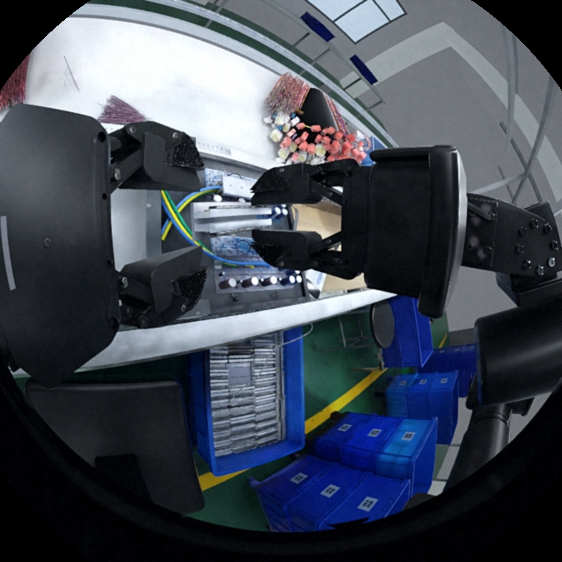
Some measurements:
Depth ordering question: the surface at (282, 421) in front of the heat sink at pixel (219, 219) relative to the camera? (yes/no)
No

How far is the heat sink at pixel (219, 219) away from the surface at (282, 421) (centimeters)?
approx 96.5 centimeters

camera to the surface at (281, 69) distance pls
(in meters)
The depth is 0.725 meters.

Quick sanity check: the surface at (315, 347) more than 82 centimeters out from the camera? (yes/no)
Yes

